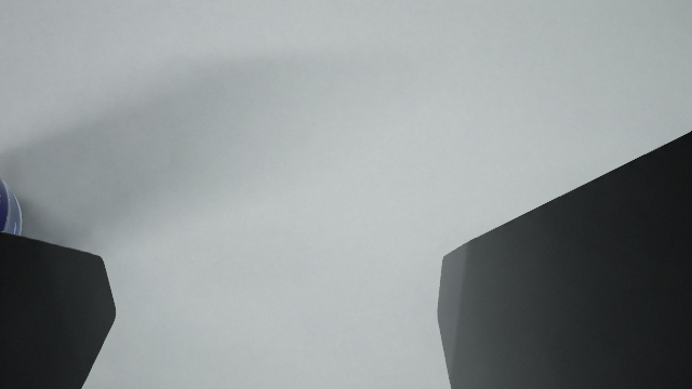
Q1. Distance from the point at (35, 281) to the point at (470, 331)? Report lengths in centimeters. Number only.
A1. 5.1

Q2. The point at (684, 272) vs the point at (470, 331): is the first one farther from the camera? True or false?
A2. False.

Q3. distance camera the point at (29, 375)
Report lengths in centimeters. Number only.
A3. 6.9

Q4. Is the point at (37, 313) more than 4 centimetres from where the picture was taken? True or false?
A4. True.

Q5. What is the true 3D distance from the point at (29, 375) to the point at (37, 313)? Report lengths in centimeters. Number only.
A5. 0.7

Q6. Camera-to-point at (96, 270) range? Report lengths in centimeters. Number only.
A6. 8.7

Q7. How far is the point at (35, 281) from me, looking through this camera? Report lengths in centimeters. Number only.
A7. 7.0

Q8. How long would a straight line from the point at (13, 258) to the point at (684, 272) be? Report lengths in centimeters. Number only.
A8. 6.4

